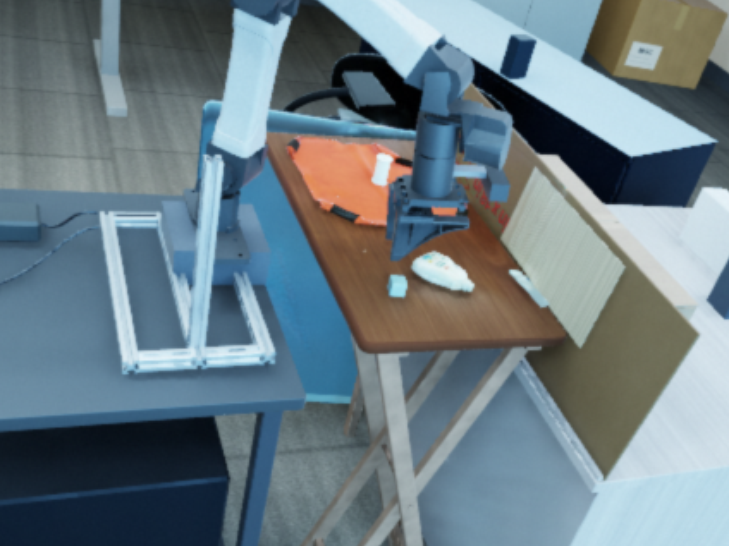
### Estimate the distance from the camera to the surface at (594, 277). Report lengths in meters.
approx. 1.22 m

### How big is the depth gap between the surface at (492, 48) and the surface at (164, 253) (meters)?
approx. 1.19 m

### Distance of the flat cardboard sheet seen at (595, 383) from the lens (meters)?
approx. 1.20 m

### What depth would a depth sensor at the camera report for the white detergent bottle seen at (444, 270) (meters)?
approx. 1.29 m

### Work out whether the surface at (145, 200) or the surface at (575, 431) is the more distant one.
the surface at (145, 200)

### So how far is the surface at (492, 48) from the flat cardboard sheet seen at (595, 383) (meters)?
approx. 1.56 m

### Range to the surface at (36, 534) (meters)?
approx. 1.21 m

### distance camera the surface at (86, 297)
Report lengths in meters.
approx. 1.22 m

